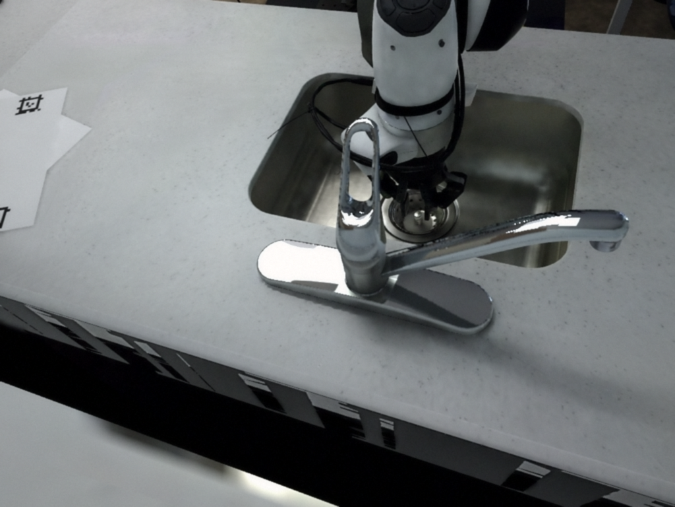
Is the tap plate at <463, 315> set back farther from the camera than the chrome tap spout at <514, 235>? Yes
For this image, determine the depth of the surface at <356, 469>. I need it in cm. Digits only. 123.8
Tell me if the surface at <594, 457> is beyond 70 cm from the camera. No
